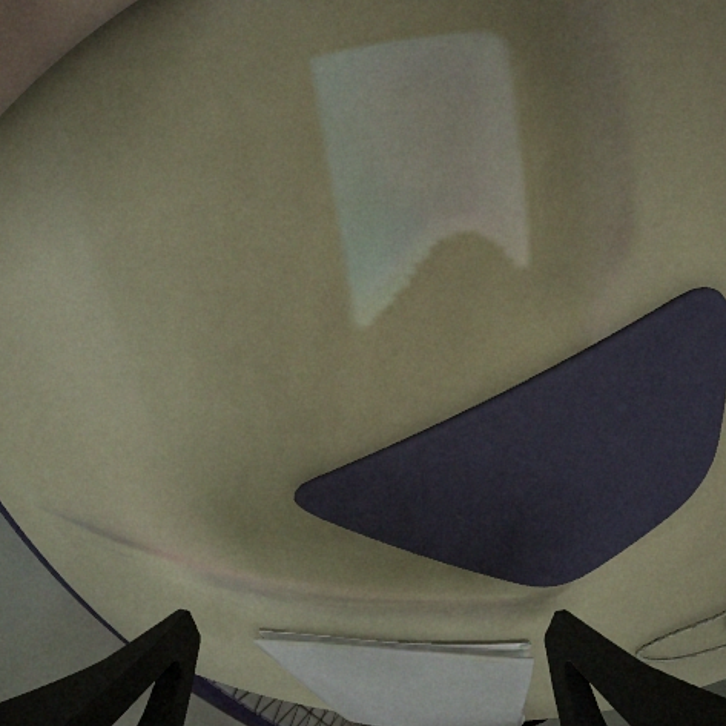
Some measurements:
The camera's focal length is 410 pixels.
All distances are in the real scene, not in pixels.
How long would a straight line from point <461, 693> to point <444, 691> be? Answer: 12 mm.
How long would a straight line from point <545, 513> to point <564, 525> be? Answer: 11 mm.
How long would a straight line from point <392, 679> to point <498, 722> be? Answer: 143 mm.
Please tell me the depth of point <545, 513> as seen from the camera. Answer: 122 mm.
In this picture, how far from the camera is point <444, 691>? Answer: 207 mm.
